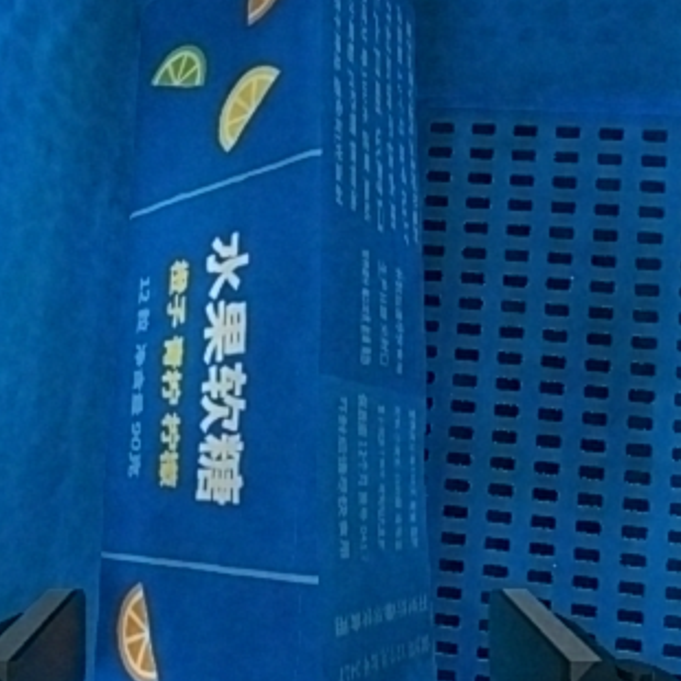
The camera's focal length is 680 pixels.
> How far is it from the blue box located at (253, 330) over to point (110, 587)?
~2.6 in
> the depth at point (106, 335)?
~6.6 in
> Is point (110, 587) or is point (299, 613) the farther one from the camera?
Point (110, 587)
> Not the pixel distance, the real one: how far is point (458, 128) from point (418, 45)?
~1.1 in
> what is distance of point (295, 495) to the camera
~4.8 in
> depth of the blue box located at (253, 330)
~5.3 in
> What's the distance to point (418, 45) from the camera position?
~7.6 in
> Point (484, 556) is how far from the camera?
~7.7 in
